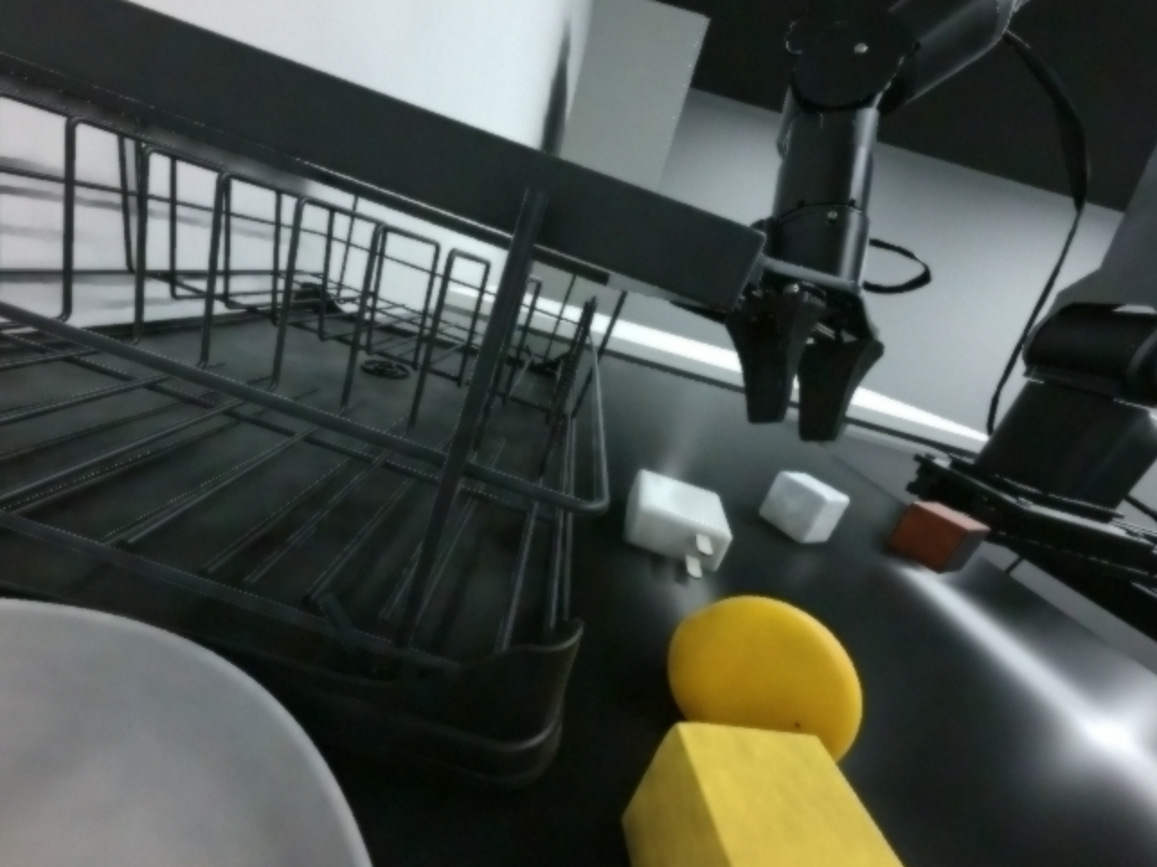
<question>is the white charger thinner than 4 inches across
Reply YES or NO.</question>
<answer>YES.</answer>
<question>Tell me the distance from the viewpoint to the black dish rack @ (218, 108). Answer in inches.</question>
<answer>2.7 inches.</answer>
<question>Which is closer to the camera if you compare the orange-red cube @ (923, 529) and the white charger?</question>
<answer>The white charger.</answer>
